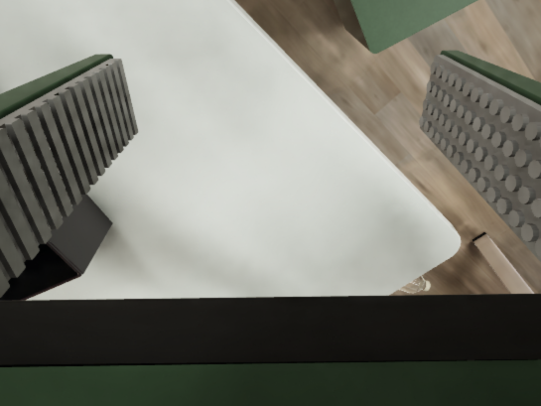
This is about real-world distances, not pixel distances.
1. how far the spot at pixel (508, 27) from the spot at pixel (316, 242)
0.943 m.
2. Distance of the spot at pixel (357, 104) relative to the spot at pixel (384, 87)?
0.083 m.
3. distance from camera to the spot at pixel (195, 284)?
0.322 m.
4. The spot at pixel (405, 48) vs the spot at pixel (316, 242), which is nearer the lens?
The spot at pixel (316, 242).
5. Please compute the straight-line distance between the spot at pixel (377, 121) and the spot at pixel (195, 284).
0.854 m.
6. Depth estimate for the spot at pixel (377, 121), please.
1.023 m.
